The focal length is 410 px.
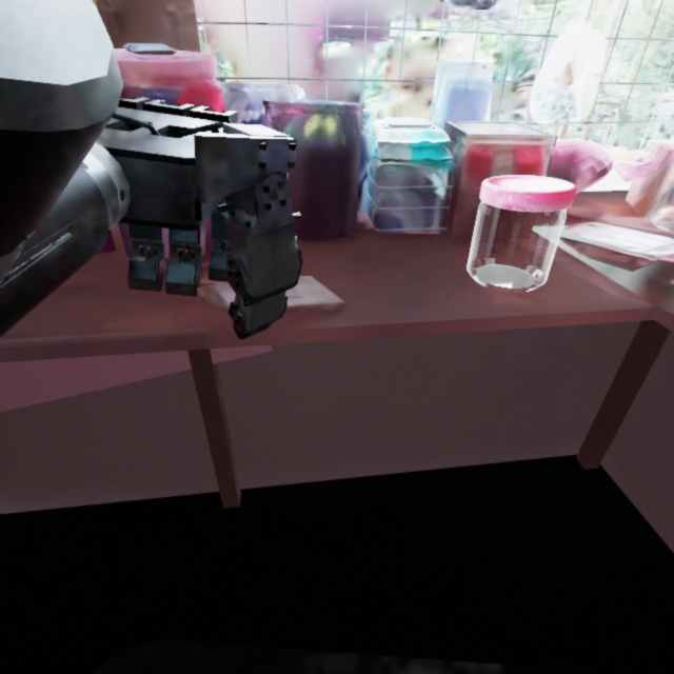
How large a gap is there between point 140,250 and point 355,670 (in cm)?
46.7

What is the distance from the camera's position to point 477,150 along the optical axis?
49.0 centimetres

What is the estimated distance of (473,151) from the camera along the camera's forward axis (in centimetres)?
49.0

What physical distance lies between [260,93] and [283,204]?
14.59 inches

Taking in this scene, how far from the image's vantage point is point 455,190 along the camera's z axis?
529 mm

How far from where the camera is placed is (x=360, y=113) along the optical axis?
0.48 meters

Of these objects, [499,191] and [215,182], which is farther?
[499,191]

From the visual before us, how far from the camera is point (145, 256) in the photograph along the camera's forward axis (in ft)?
1.18

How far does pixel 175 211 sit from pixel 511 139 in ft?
1.42

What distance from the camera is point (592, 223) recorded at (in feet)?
1.84

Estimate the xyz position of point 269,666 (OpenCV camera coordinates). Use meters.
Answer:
(-0.071, 0.343, 0.430)

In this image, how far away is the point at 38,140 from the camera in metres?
0.03

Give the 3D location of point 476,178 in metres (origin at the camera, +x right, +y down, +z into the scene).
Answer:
(0.171, -0.194, 0.505)

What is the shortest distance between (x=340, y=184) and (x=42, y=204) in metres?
0.50

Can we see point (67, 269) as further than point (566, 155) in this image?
No

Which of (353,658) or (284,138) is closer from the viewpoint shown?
(284,138)

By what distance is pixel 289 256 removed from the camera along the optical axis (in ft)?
0.82
